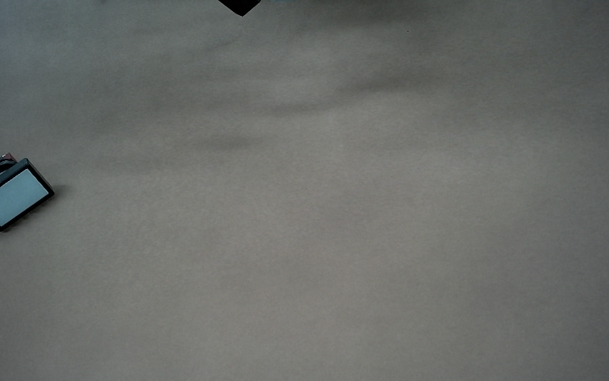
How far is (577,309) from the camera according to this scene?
45.6 centimetres

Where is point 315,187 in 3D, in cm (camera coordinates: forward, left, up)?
(59.2, -0.7, 0.2)

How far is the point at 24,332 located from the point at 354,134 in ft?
0.841

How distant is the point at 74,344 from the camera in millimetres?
588

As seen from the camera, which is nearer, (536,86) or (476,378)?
(476,378)

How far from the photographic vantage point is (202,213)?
621mm

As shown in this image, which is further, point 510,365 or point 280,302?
point 280,302

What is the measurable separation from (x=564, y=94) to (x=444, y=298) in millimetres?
155

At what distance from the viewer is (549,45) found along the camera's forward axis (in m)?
0.591

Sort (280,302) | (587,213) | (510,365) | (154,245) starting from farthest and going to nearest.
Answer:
(154,245)
(280,302)
(587,213)
(510,365)

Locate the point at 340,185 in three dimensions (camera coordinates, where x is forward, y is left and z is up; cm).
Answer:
(58.4, -2.3, 0.3)

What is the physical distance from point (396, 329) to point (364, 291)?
3.5 centimetres

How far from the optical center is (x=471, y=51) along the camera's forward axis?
61.8 cm

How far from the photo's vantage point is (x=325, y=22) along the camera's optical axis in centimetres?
71.1

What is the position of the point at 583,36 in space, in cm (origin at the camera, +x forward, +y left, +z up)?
(58.4, -17.6, 9.8)

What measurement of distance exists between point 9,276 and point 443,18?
1.184 ft

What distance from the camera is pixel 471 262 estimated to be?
1.646ft

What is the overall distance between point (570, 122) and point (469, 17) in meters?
0.137

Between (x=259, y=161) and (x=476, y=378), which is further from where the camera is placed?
(x=259, y=161)

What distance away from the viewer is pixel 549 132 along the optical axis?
54.1cm

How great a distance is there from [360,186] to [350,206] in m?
0.017

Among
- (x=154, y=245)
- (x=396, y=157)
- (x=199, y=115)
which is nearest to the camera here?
(x=396, y=157)

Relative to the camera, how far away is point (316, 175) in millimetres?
600
